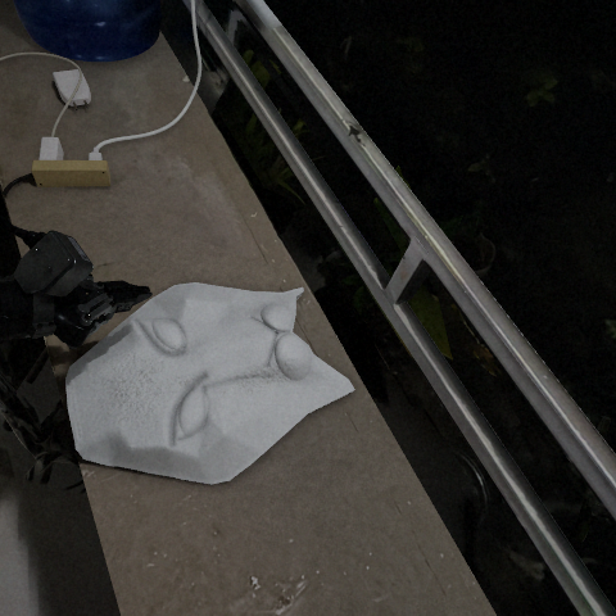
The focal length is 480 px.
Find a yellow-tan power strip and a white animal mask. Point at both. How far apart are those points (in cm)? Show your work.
Yellow-tan power strip: at (67, 177), depth ≈ 75.9 cm
White animal mask: at (205, 411), depth ≈ 56.9 cm
Difference in the image plane ≈ 42.2 cm
Depth difference = 75.9 − 56.9 = 19.0 cm
Distance = √(difference in the image plane² + depth difference²) = √(42.2² + 19.0²) = 46.3 cm
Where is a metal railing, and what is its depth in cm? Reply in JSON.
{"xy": [598, 469], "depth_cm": 40.9}
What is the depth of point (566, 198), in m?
1.91
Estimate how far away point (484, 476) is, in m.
1.24
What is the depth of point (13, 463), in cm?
105.8
